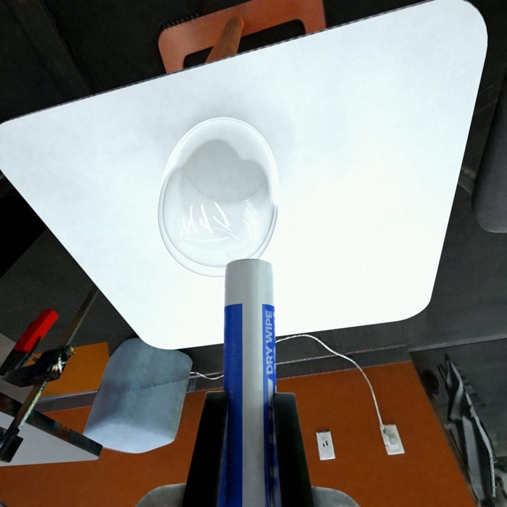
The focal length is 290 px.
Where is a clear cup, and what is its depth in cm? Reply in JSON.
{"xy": [216, 202], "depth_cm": 15.3}
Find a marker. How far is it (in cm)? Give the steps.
Location: (241, 354)
Endpoints: (223, 382), (276, 382)
Size in pixels = 276 - 223 = 53 px
True size ~ 1.7 cm
Depth = focal length * true size / size in pixels = 290 * 1.7 / 53 = 9.3 cm
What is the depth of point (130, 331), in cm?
153.6
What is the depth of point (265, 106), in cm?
22.2
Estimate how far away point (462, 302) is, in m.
1.374
